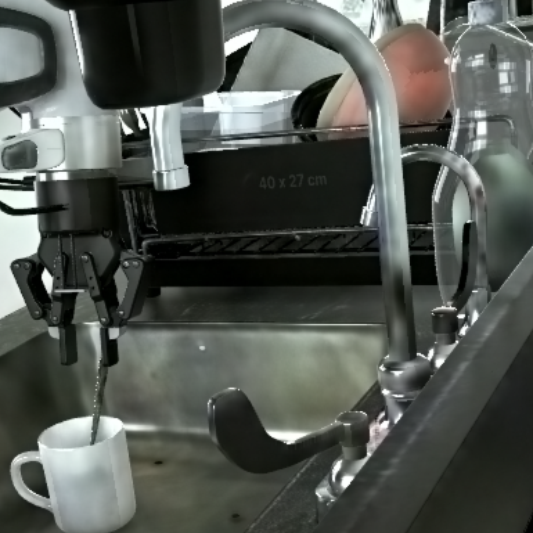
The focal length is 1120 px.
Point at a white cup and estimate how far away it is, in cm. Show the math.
Position in the image: (92, 482)
Edge pixels: (15, 487), (131, 469)
Apparent size = sqrt((131 - 15)^2 + (487 - 469)^2) = 117 px
True size ≈ 10.9 cm
Depth = focal length * true size / apparent size = 1120 * 10.9 / 117 = 104.3 cm
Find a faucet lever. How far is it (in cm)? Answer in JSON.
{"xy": [251, 443], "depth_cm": 59.9}
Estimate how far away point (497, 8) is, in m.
0.901
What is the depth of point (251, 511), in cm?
101.1
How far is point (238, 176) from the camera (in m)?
1.110
